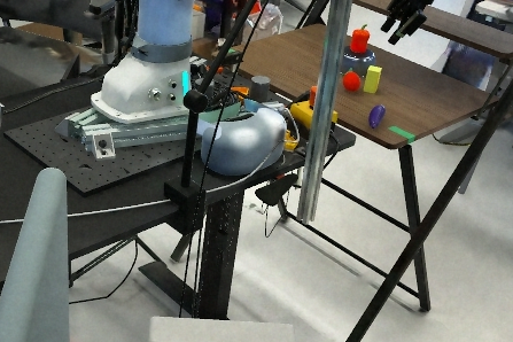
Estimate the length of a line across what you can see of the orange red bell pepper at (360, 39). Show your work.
True size ≈ 7.1 cm
Edges: (358, 52), (363, 25)
Apparent size = √((363 − 358)² + (52 − 25)²) = 27 px
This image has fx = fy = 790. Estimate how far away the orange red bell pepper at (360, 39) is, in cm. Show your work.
Depth = focal length × true size ÷ apparent size = 790 × 7.1 ÷ 27 = 207.7 cm
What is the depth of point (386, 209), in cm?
288.8
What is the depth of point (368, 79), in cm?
200.1
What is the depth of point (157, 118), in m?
1.64
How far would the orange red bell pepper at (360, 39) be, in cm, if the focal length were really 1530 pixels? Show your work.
Depth = focal length × true size ÷ apparent size = 1530 × 7.1 ÷ 27 = 402.3 cm
